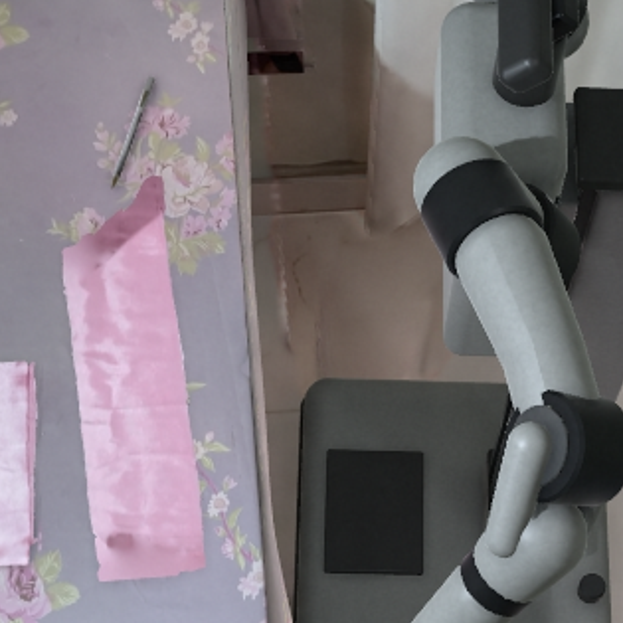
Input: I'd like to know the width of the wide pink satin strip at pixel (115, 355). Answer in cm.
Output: It's about 11 cm across.
